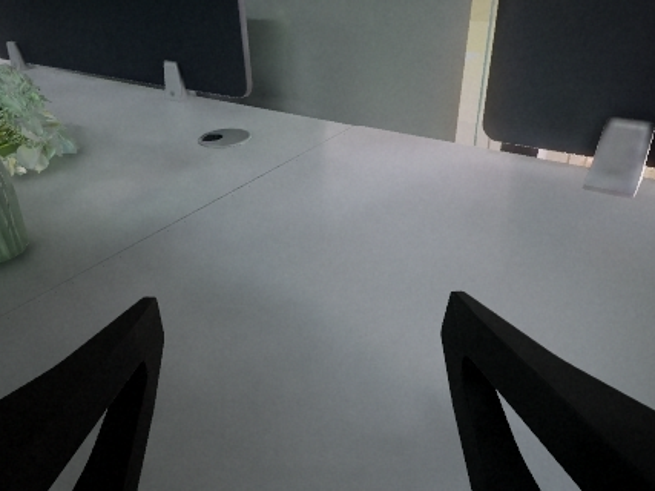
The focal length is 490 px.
| the grey grommet cap located at (227,135)/the surface at (629,329) closer to camera | the surface at (629,329) |
| the surface at (236,329)/the surface at (579,66) closer to camera | the surface at (236,329) |
| the surface at (347,241)/the surface at (617,438) closer to camera | the surface at (617,438) |
| distance camera to the surface at (194,120) | 70.9 cm |
| the surface at (236,329) → the grey grommet cap located at (227,135) length | 38.1 cm |
| lens-to-surface at (441,77) distance | 73.3 cm |
